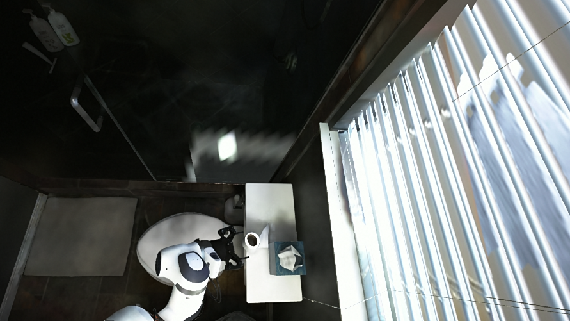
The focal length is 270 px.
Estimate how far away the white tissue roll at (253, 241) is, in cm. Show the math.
Physical span: about 11.3 cm
Opposite edges: (243, 247), (267, 235)
Span in pixels = sqrt((267 - 243)^2 + (247 - 235)^2) = 27 px
Distance = focal length * physical span / span in pixels = 270 * 11.3 / 27 = 113.0 cm
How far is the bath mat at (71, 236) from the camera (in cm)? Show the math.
Physical span: about 59.5 cm
Opposite edges: (34, 236), (131, 236)
Span in pixels = 131 - 34 = 97 px
Distance = focal length * physical span / span in pixels = 270 * 59.5 / 97 = 165.6 cm
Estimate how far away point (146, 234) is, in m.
1.41
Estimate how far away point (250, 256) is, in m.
1.08
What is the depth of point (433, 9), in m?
0.48
